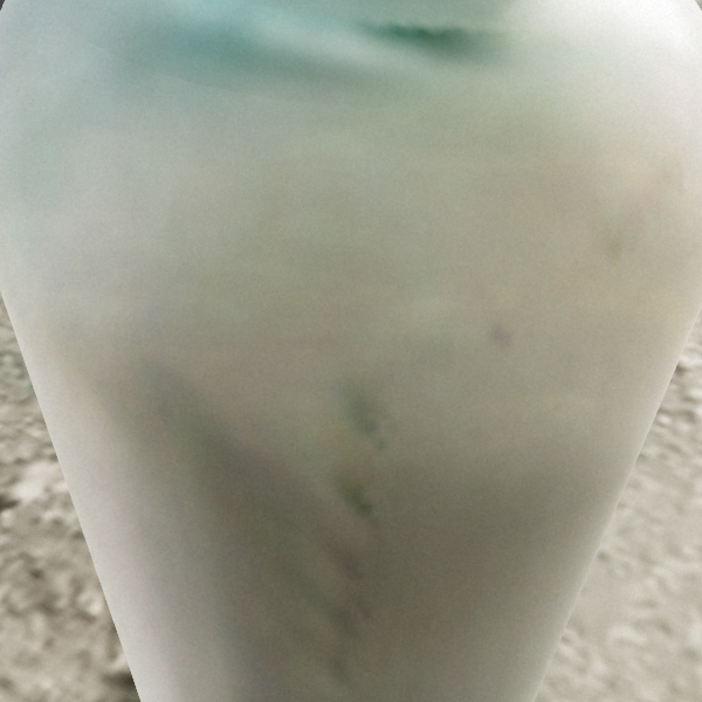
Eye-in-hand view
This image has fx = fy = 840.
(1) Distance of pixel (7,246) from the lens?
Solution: 66 millimetres
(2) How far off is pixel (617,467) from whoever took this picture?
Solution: 81 millimetres
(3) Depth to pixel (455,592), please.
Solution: 80 millimetres
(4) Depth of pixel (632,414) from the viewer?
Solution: 74 millimetres
